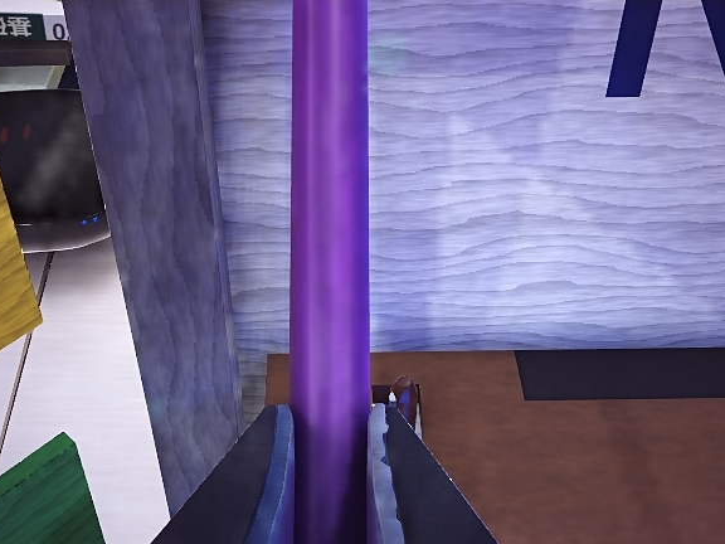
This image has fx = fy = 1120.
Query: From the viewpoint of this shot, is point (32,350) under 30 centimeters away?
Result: No.
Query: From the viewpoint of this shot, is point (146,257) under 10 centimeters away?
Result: No.
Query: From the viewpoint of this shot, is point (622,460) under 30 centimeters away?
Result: Yes.
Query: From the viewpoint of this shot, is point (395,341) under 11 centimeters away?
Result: No.
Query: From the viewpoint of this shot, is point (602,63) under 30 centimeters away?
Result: Yes.
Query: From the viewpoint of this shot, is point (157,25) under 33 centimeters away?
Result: Yes.
